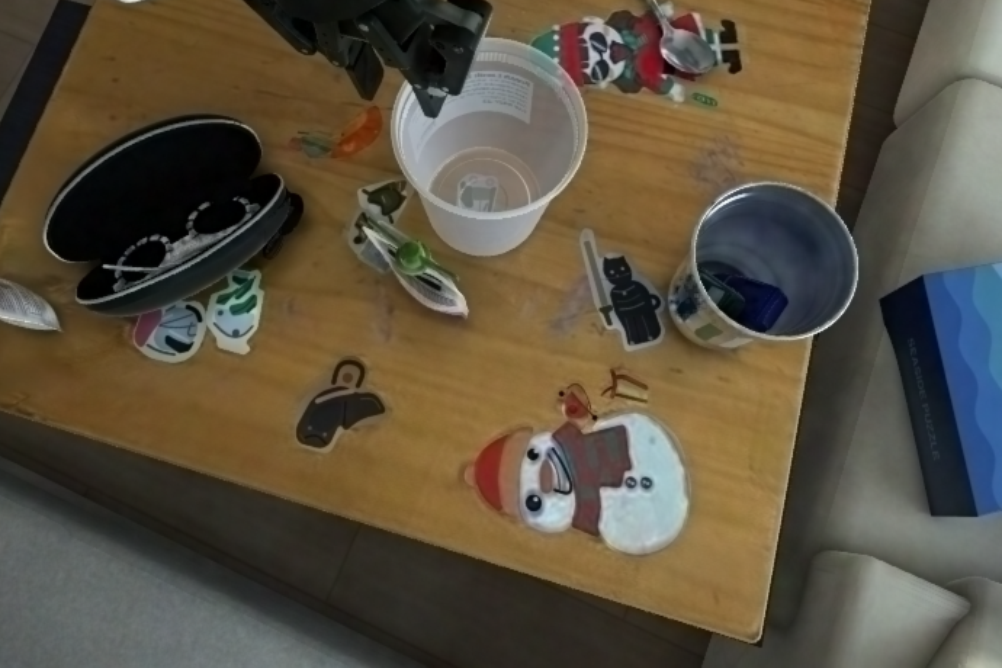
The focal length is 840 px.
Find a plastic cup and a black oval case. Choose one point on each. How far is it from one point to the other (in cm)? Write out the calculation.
Plastic cup: at (478, 164), depth ≈ 63.5 cm
Black oval case: at (83, 217), depth ≈ 61.0 cm
Gap across the image ≈ 29.2 cm
Depth gap = 63.5 − 61.0 = 2.5 cm
Distance = √(gap across the image² + depth gap²) = √(29.2² + 2.5²) = 29.3 cm
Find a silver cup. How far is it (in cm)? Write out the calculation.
Location: (747, 230)
Edges: (673, 275), (855, 248)
Span in the image = √((855 − 673)² + (275 − 248)²) = 184 px
Physical span ≈ 11.2 cm
Depth = focal length × physical span / span in the image = 840 × 11.2 / 184 = 51.1 cm
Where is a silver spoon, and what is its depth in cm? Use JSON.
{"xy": [674, 42], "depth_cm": 66.2}
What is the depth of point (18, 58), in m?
1.734
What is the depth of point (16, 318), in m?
0.544
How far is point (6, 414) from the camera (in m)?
1.528
